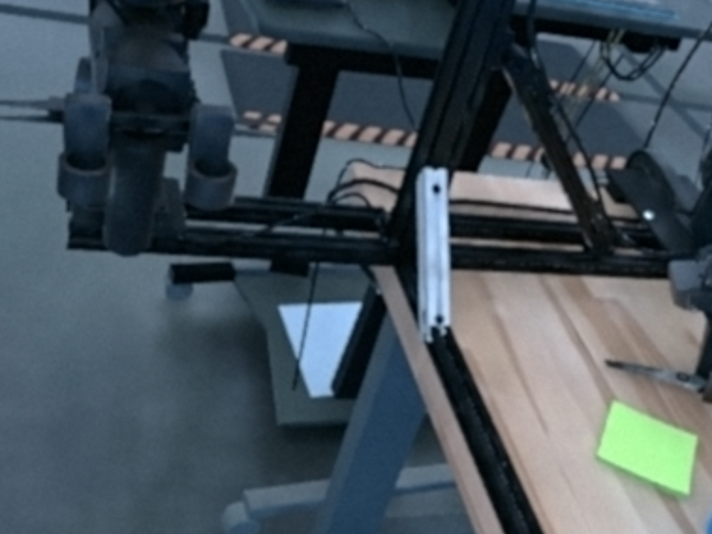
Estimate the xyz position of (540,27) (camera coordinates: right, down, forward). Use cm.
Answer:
(24.6, -32.0, 124.4)

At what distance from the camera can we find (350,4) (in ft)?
3.866

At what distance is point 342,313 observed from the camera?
2036 millimetres

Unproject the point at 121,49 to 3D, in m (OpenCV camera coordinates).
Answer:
(-0.141, -0.131, 0.587)

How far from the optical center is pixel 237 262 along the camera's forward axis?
2062 millimetres

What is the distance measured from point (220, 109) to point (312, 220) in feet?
1.094

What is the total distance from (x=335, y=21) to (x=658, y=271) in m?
0.486

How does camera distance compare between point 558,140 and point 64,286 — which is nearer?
point 558,140

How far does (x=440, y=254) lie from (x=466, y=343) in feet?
0.264

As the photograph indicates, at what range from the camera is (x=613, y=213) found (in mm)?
1070

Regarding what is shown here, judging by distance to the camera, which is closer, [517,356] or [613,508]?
[613,508]

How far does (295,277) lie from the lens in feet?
6.891

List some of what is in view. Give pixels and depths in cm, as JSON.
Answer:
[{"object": "green sticky notes", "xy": [649, 454], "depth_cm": 74.5}]

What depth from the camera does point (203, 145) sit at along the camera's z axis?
1.874 feet

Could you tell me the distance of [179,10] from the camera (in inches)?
26.89

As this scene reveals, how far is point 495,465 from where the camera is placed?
67.5cm

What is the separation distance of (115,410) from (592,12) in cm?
110.5

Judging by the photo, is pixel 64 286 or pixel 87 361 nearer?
pixel 87 361
